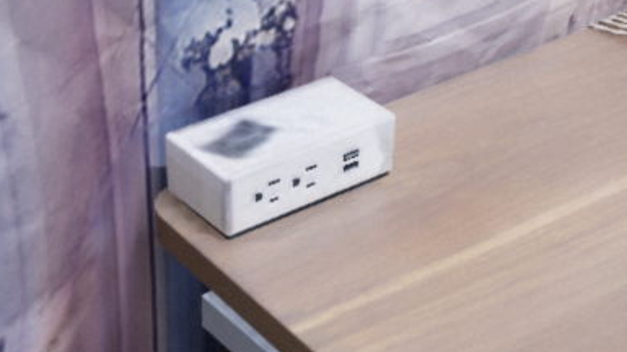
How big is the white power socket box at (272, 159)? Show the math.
True span: about 15.5 cm
Edge pixels: (174, 195), (395, 116)
Apparent span = sqrt((395 - 174)^2 + (195 - 116)^2) = 235 px
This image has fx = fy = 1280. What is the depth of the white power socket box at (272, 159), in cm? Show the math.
Distance = focal length * true span / apparent span = 1280 * 15.5 / 235 = 84.4 cm
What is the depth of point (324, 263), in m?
0.801
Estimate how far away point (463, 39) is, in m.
0.978
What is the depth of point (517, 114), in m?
0.949
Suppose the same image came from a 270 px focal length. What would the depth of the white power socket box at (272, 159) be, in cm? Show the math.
Distance = focal length * true span / apparent span = 270 * 15.5 / 235 = 17.8 cm
